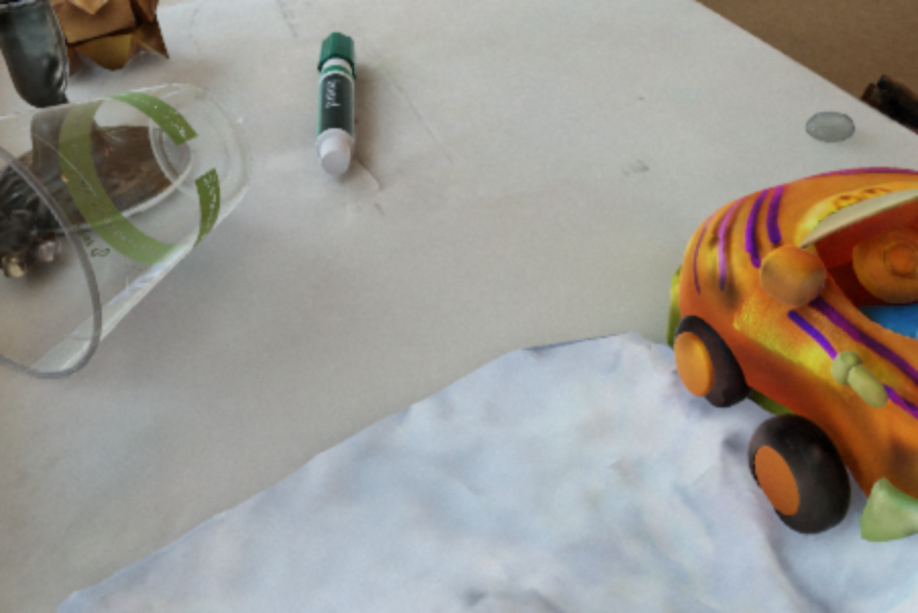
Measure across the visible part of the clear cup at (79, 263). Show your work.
True span ≈ 8.4 cm
Opposite edges: (56, 105), (93, 358)
Span in pixels = √((93 - 56)² + (358 - 105)²) = 256 px
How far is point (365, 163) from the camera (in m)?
0.38
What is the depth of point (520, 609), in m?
0.18
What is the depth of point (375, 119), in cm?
41.6
